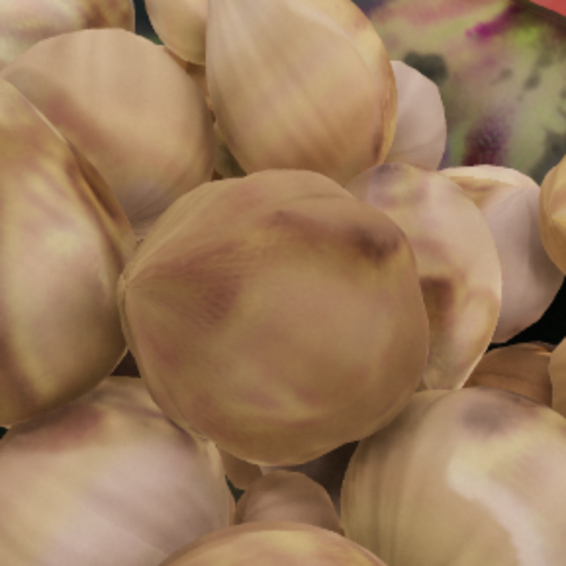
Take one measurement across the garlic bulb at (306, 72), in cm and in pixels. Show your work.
Physical size ≈ 3.6 cm
Edges: (205, 69), (395, 76)
Apparent size = √((395 − 205)² + (76 − 69)²) = 190 px
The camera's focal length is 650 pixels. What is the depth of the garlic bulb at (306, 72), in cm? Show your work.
Depth = focal length × physical size ÷ apparent size = 650 × 3.6 ÷ 190 = 12.3 cm
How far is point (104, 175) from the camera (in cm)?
11.3
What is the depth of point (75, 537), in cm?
8.4
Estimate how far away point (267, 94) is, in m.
0.116
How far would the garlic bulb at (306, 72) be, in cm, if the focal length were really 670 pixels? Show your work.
Depth = focal length × physical size ÷ apparent size = 670 × 3.6 ÷ 190 = 12.7 cm
